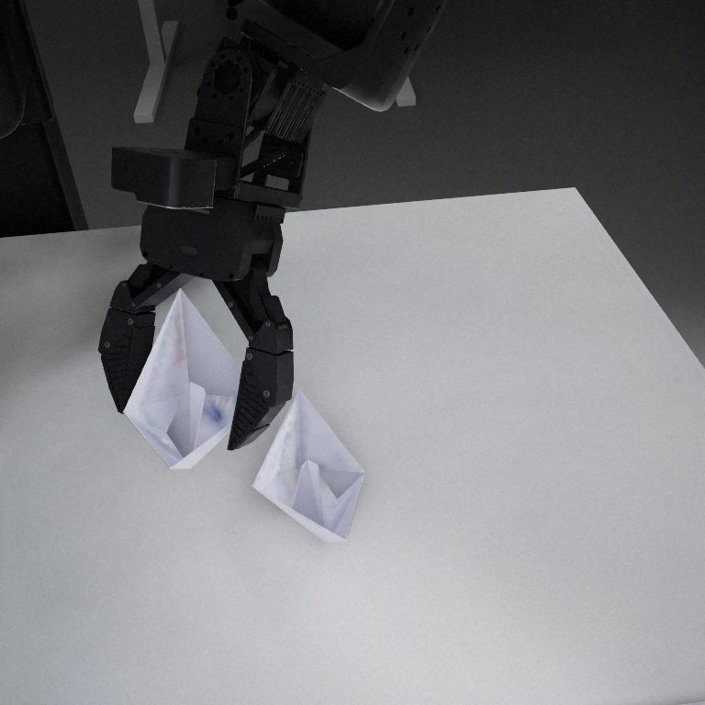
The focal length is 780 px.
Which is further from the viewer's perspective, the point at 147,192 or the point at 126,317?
the point at 126,317

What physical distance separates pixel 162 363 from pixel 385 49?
28.1 cm

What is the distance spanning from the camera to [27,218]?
1026mm

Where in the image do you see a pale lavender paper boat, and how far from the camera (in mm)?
(298, 453), 670 mm

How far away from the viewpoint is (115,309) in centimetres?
56.8

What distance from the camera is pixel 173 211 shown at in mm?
522

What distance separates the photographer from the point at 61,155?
108.9 centimetres

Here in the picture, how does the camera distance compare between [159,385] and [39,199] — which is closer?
[159,385]

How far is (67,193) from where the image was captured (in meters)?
1.065

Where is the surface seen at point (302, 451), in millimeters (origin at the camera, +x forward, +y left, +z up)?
(671, 43, -84)

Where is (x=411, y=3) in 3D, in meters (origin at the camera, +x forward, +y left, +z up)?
(0.473, -0.036, 0.210)

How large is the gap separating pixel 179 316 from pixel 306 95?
192mm

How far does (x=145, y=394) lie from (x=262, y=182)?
0.182m

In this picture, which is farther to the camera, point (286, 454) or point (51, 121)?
point (51, 121)

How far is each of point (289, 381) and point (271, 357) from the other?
26 mm

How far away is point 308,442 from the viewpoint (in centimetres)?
66.5

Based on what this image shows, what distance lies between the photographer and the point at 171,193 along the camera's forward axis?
1.410 ft

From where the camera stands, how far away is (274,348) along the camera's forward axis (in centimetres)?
52.3
